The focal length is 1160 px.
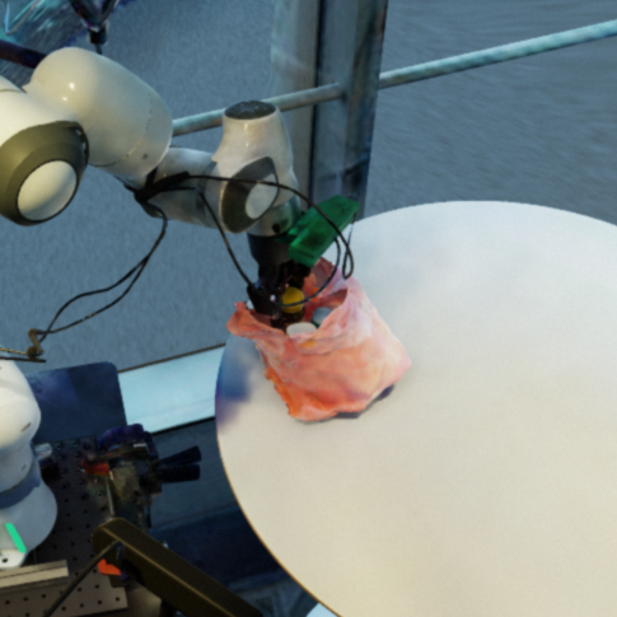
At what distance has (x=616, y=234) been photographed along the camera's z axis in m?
2.051

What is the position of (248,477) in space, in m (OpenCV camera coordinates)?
(-0.086, 0.244, 1.665)

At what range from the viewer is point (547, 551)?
63.61 inches

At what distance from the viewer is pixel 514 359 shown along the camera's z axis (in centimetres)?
184.8

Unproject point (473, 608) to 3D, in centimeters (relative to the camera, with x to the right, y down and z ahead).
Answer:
(22.0, 40.0, 154.7)

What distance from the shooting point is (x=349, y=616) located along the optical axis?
5.006ft

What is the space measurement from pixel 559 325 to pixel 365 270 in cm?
32.2

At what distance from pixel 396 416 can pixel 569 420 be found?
25.7cm

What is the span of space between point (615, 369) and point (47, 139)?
1.048 metres

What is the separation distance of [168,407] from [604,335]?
1438 mm

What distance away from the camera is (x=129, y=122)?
125.2 centimetres

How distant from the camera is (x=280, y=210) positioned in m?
1.594

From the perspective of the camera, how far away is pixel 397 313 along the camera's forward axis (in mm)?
1899

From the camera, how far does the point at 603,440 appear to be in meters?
1.752

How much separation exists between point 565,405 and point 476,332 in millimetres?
185

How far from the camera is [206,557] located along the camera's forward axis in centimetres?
276.3

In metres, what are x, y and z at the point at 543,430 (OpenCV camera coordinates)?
(0.347, 0.183, 1.757)

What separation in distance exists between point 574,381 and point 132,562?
100.3cm
